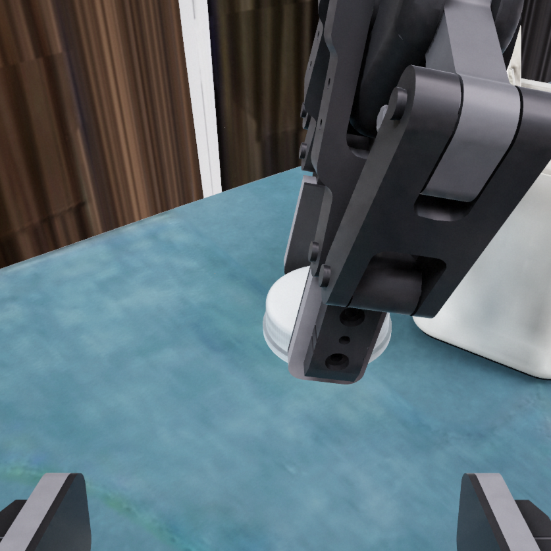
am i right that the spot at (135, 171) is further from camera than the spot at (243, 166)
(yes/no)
no
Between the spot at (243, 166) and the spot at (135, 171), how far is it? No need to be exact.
~28 cm
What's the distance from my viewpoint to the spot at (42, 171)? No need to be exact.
~81 cm
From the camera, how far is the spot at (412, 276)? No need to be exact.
~13 cm
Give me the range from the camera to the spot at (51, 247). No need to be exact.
~86 cm
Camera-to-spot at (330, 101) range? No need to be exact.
~14 cm
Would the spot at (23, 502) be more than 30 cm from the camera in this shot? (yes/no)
no
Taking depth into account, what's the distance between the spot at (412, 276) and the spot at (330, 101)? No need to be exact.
~4 cm
